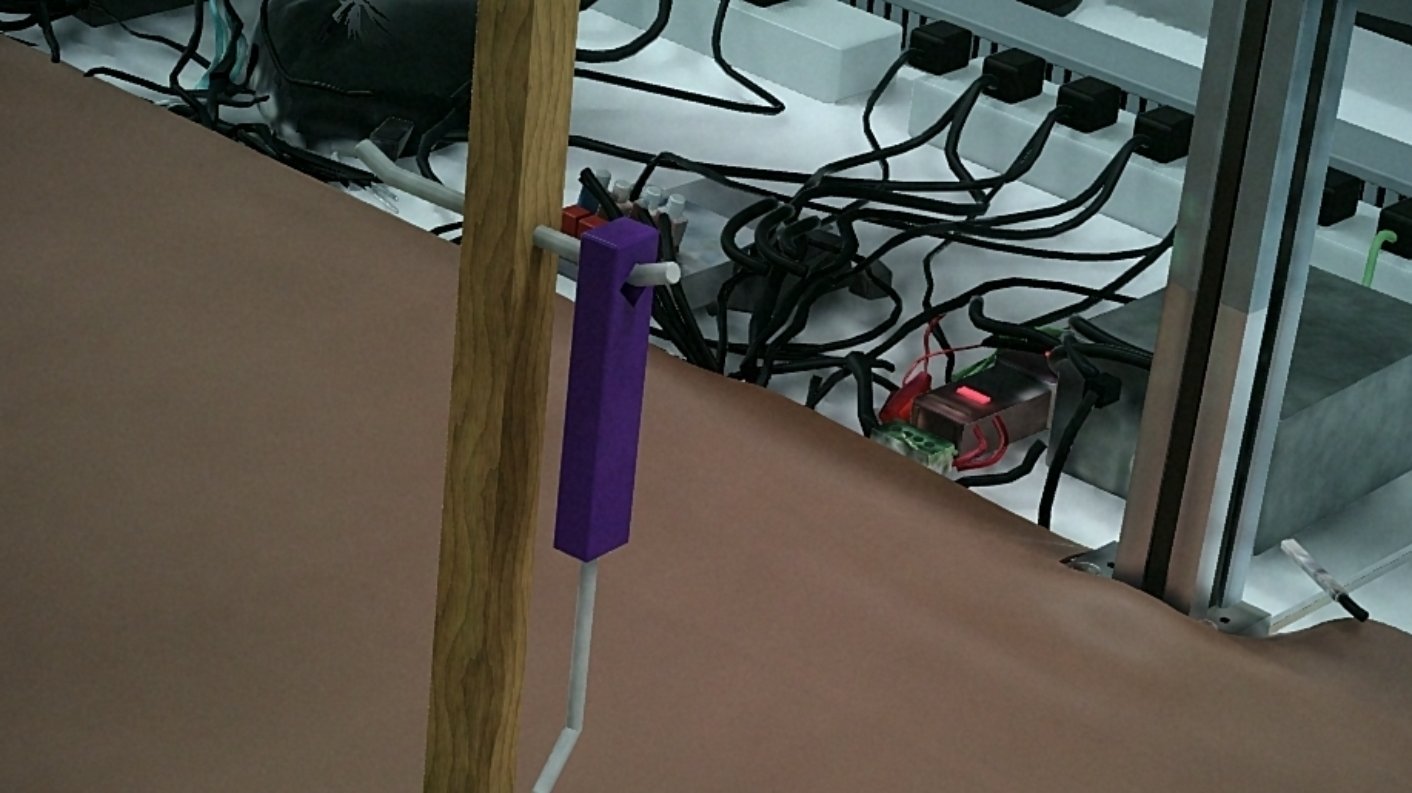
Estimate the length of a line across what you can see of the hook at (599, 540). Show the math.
Actual size ≈ 2.1 cm
Opposite edges: (554, 536), (625, 543)
Size in the image = √((625 − 554)² + (543 − 536)²) = 71 px
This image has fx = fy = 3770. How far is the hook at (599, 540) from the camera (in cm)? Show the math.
Distance from the camera = focal length × actual size / size in the image = 3770 × 2.1 / 71 = 111.5 cm
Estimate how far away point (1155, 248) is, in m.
1.878
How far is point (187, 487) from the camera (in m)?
1.551
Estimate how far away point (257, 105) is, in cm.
196.7
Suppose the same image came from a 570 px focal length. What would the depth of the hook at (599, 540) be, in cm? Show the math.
Distance from the camera = focal length × actual size / size in the image = 570 × 2.1 / 71 = 16.9 cm
